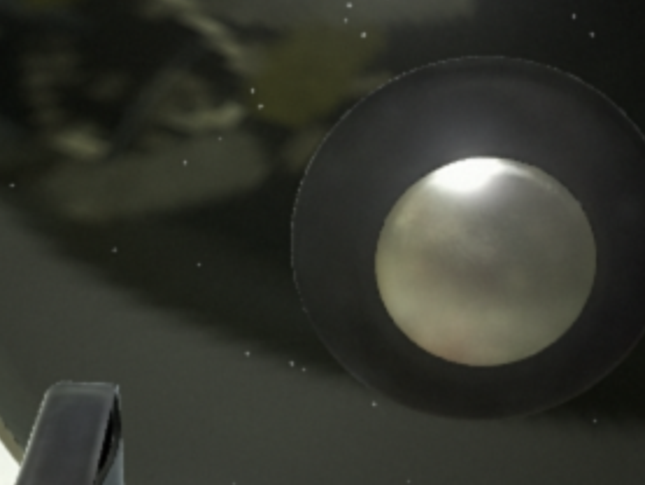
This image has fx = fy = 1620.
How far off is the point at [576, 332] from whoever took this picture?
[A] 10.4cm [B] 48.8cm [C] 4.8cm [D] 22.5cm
D
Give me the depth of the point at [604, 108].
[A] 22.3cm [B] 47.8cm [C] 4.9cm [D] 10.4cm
A
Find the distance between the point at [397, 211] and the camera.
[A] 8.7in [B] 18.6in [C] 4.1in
A
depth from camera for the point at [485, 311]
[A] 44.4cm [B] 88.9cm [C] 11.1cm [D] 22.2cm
D
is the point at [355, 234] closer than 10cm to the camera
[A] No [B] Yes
A
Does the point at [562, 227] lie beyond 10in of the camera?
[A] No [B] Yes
A
